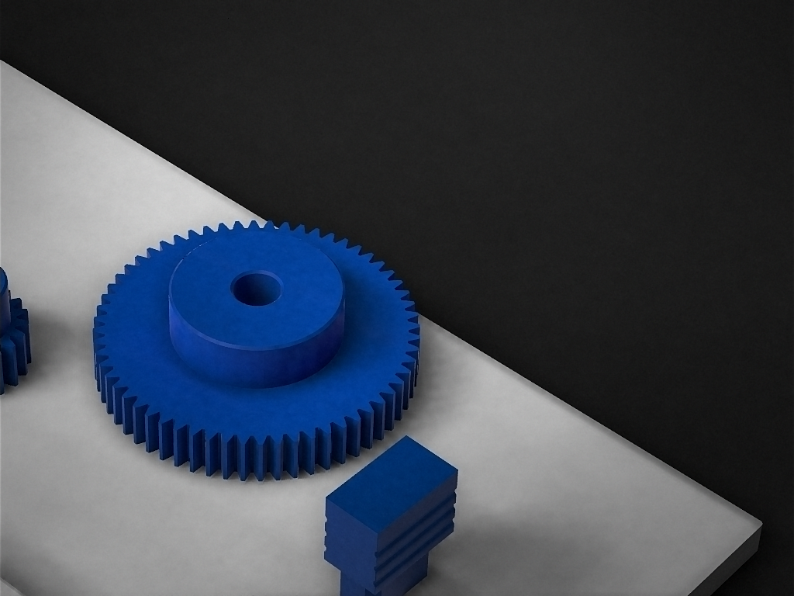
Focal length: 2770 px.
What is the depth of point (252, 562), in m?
0.502
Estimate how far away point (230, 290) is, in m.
0.525
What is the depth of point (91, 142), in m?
0.588
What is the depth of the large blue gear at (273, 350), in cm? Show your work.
Actual size ≈ 6.2 cm
Edges: (94, 350), (419, 350)
Size in pixels = 419 - 94 = 325 px
Distance = focal length · actual size / size in pixels = 2770 · 6.2 / 325 = 52.8 cm
